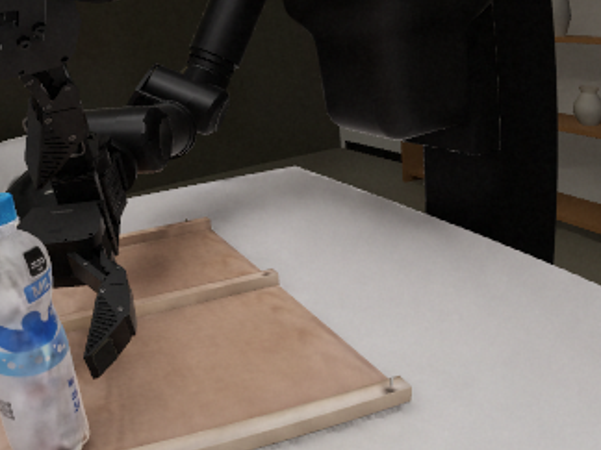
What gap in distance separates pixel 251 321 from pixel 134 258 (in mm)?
288

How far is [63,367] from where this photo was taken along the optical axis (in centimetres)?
41.7

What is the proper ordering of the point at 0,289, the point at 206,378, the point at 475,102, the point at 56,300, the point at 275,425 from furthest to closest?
1. the point at 475,102
2. the point at 56,300
3. the point at 206,378
4. the point at 275,425
5. the point at 0,289

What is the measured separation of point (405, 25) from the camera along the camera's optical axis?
0.735 meters

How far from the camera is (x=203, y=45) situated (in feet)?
3.088

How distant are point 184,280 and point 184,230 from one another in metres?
0.198

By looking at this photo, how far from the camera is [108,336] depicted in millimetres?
449

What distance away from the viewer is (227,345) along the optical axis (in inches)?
23.85

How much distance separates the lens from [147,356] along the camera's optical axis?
0.591m

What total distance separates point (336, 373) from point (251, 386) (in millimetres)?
75

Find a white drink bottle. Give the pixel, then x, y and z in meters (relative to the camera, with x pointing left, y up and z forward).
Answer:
(34,430), at (0.184, -0.146, 0.407)

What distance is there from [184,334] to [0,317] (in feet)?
0.881

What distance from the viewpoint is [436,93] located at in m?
0.799

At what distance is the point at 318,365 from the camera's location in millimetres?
559

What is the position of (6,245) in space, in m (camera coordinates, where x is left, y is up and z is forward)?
(0.188, -0.012, 0.382)

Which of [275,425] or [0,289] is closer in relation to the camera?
[0,289]

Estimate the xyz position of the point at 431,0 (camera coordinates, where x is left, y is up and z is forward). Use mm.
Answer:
(-161, 261, 720)
